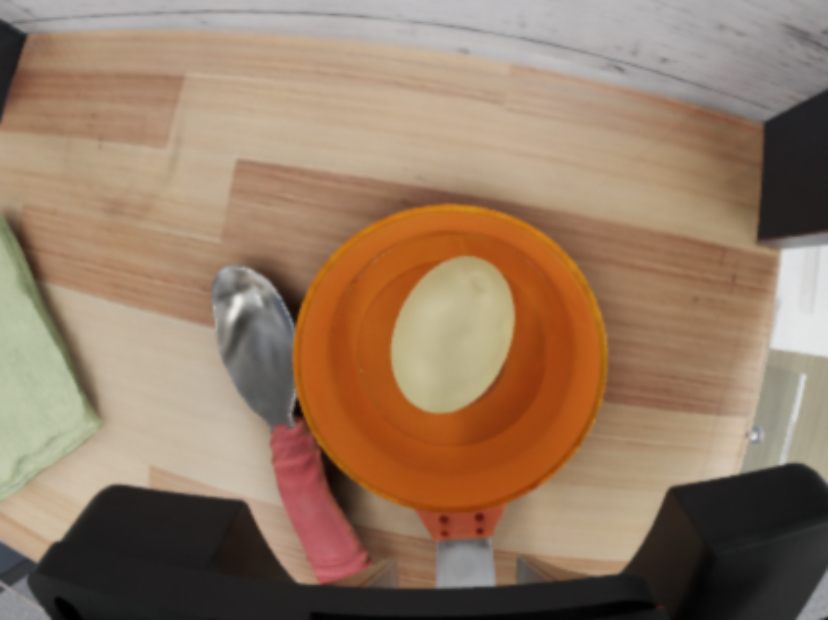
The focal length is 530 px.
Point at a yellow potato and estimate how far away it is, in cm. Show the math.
Position in the image: (451, 323)
Edge pixels: (417, 406), (489, 262)
Size in the image = √((489 - 417)² + (406 - 262)²) = 161 px
Real size ≈ 4.5 cm
Depth = focal length × real size / size in the image = 530 × 4.5 / 161 = 14.8 cm
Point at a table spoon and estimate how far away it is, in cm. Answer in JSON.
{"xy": [255, 362], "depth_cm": 16.6}
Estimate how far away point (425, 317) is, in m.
0.138
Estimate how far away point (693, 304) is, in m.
0.166
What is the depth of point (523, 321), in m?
0.165
